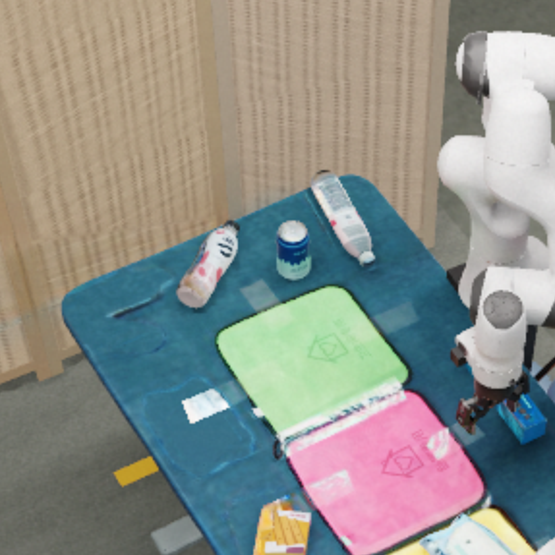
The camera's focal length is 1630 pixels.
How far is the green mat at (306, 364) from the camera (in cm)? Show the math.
True size ≈ 39.8 cm
Opposite edges: (215, 334), (405, 398)
Size in pixels = √((405 − 215)² + (398 − 334)²) = 200 px
Depth = focal length × true size ÷ size in pixels = 1630 × 39.8 ÷ 200 = 324.4 cm
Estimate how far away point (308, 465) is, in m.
3.008
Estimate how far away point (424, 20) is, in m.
3.692
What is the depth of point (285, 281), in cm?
327.6
